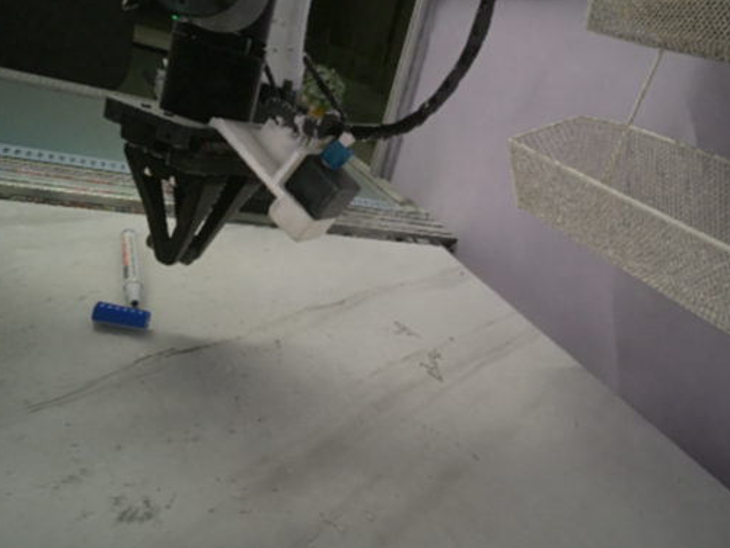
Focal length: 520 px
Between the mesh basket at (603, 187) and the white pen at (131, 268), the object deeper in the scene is the white pen.
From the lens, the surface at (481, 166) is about 0.77 metres away.
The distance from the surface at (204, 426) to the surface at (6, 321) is 0.15 metres.
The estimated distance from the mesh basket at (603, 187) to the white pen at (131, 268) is 0.37 metres.
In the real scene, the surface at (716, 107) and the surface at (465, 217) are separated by 0.39 metres, point to point.
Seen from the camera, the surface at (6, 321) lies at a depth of 0.36 metres.
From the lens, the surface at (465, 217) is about 0.80 metres away.
